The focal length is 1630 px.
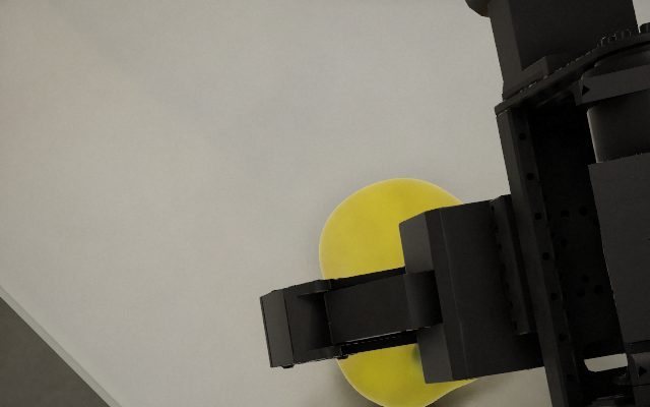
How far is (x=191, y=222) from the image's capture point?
73.6 cm

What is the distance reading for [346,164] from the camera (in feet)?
2.445

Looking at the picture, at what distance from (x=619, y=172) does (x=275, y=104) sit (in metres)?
0.371

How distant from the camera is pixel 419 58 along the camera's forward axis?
0.769 metres

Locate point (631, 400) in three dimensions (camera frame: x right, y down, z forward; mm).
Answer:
(84, 54, 445)

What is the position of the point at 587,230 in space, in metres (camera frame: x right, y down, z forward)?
(0.079, 0.008, 0.491)

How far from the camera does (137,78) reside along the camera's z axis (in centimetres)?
77.3

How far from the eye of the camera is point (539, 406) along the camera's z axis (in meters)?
0.687

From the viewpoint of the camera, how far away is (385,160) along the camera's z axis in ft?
2.444

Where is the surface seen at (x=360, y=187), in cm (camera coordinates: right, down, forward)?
(1.6, -0.7, 73.9)

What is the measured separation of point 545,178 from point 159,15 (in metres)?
0.342

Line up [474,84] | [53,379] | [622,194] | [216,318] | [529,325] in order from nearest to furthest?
[622,194] < [529,325] < [216,318] < [474,84] < [53,379]

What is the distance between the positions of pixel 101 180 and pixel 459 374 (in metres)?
0.293

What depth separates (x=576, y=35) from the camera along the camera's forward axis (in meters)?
0.476

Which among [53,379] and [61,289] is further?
[53,379]

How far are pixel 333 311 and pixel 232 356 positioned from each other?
0.163 meters

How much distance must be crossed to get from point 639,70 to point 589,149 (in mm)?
88

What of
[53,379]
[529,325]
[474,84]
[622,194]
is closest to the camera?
[622,194]

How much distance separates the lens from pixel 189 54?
0.777m

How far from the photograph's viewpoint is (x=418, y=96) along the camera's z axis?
75.9 centimetres

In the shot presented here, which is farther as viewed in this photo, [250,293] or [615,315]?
[250,293]

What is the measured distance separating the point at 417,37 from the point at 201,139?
0.115m
